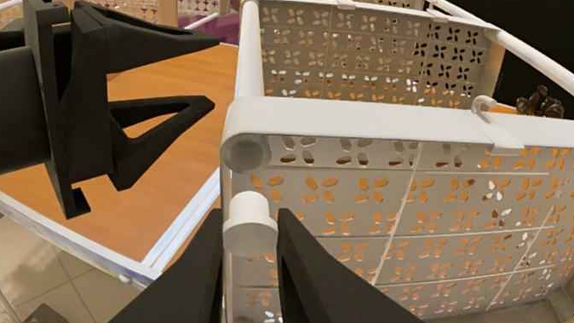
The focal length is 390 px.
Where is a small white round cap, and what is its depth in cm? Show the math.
Location: (249, 241)
Edge pixels: (247, 256), (254, 191)
Span in pixels = sqrt((254 - 247)^2 + (256 - 191)^2) = 65 px
Real span ≈ 2.1 cm
Distance = focal length * real span / span in pixels = 390 * 2.1 / 65 = 12.6 cm
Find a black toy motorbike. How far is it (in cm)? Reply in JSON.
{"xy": [523, 105], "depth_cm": 63.9}
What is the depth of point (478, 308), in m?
0.276
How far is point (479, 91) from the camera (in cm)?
45.8
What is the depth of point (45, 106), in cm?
13.7
